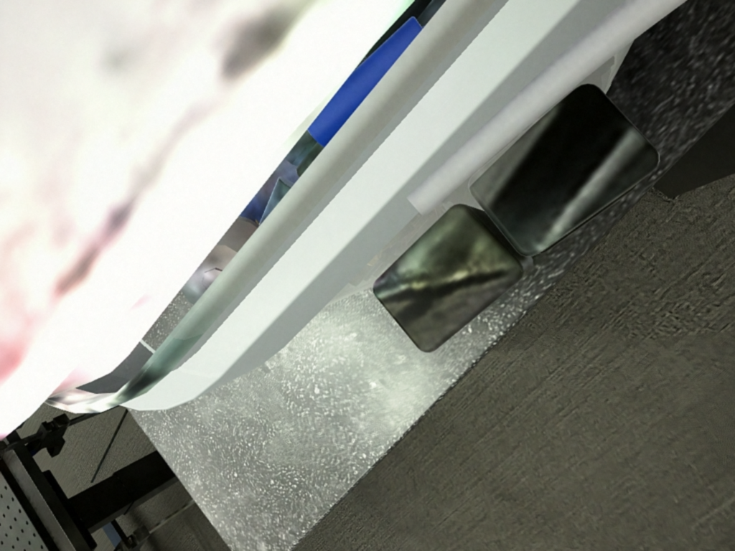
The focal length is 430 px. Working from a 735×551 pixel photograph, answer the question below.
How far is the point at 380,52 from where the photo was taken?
13.8 cm

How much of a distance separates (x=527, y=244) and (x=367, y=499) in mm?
1378

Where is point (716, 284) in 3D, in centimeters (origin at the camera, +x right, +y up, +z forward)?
(76.3, -2.0, 94.3)

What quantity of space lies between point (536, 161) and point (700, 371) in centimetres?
107.8

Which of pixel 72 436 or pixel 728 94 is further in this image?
pixel 72 436

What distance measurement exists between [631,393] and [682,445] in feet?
0.490

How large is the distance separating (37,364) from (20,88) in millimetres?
48

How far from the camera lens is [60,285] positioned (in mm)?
69

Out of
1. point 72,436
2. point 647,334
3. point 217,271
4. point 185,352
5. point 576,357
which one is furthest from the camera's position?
point 72,436

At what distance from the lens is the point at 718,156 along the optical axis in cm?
58.4

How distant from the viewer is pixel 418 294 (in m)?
0.197

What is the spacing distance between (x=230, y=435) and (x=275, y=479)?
0.199 feet

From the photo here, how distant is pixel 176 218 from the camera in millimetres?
62

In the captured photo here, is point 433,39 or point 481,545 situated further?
point 481,545

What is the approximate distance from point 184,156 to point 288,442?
1.191ft

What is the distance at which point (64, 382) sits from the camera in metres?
0.086

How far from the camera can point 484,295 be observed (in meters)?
0.184

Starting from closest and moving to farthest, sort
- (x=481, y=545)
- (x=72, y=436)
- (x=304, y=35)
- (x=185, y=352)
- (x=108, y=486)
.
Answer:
1. (x=304, y=35)
2. (x=185, y=352)
3. (x=108, y=486)
4. (x=481, y=545)
5. (x=72, y=436)

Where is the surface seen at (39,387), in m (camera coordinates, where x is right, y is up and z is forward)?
(-0.054, -0.018, 0.071)

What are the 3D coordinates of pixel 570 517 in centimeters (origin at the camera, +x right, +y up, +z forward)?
(51.9, -62.1, 110.6)

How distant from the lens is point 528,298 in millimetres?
289

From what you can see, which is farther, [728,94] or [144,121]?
[728,94]

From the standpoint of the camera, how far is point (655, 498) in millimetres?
1023
